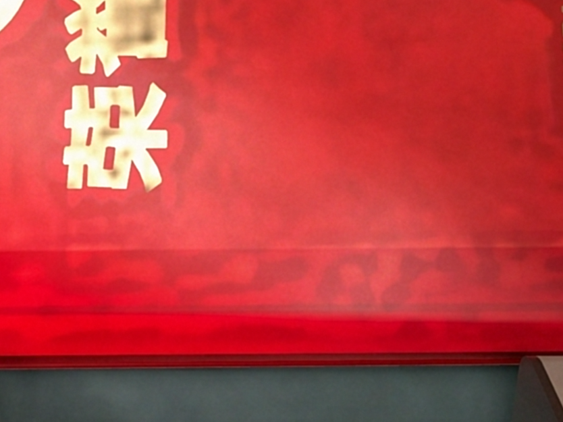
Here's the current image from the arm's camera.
[INFO] TCP correction for pixel x=9, y=323: left 2 inches and up 0 inches
[INFO] lateral and vertical gripper move to pixel x=507, y=325: right 2 inches and up 0 inches
[INFO] planar fingertip move to pixel x=71, y=4: left 1 inch and up 2 inches
[INFO] pixel x=71, y=4 depth estimate: 5 inches
